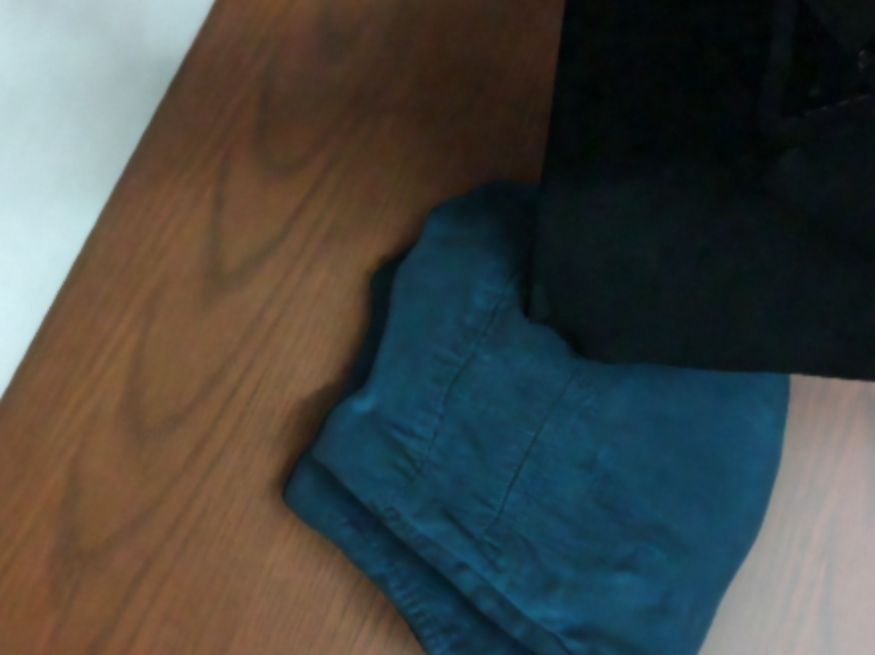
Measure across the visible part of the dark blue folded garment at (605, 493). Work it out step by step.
Real span ≈ 24.8 cm
Endpoints: (352, 370), (744, 561)
Apparent span = √((744 − 352)² + (561 − 370)²) = 436 px
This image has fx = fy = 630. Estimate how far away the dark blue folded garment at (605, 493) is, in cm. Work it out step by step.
Depth = focal length × real span ÷ apparent span = 630 × 24.8 ÷ 436 = 35.8 cm
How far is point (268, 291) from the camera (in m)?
0.428
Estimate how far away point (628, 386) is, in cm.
33.7
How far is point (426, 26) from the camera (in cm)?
47.6
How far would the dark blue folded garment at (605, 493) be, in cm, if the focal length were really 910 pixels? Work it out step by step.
Depth = focal length × real span ÷ apparent span = 910 × 24.8 ÷ 436 = 51.8 cm
